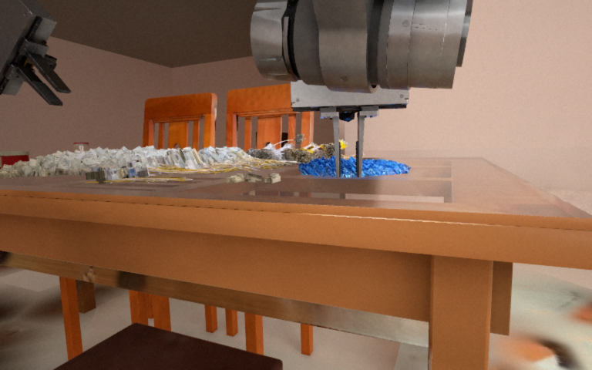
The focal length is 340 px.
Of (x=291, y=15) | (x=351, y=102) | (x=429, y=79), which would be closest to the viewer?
(x=429, y=79)

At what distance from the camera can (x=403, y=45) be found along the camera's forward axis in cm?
21.4

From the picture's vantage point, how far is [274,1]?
0.249 meters

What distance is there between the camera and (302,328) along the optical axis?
1360 mm

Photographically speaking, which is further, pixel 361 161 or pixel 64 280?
pixel 64 280

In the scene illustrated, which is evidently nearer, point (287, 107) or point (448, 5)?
point (448, 5)

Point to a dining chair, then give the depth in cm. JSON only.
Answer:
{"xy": [183, 113], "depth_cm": 156.4}

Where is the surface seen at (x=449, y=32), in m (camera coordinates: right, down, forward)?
(0.091, -0.090, 0.204)

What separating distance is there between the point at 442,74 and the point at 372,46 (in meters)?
0.048

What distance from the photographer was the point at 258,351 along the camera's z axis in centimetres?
99.2

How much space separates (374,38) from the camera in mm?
222

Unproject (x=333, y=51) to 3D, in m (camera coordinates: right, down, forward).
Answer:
(0.025, -0.089, 0.230)

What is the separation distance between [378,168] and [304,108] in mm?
155

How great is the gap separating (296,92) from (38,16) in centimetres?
45.1

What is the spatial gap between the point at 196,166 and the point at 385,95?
389 millimetres

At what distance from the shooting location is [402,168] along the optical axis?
569 mm

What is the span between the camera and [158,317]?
113.7cm

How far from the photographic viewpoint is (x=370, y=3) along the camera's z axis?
0.694ft
